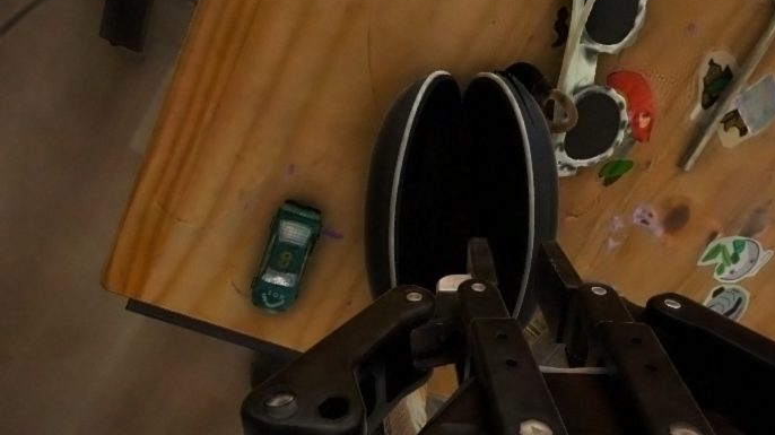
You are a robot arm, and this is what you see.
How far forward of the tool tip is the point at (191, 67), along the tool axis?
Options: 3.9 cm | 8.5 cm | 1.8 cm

8.5 cm

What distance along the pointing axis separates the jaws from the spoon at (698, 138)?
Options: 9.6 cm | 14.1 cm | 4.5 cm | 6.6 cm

14.1 cm

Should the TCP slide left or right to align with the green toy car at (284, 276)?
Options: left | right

left

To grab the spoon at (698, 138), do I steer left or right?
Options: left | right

right

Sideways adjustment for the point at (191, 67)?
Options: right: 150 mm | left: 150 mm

left: 150 mm

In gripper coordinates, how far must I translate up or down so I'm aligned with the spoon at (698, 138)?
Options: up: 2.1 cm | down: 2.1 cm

up: 2.1 cm

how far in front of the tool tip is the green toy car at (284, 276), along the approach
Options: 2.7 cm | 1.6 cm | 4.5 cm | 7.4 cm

7.4 cm

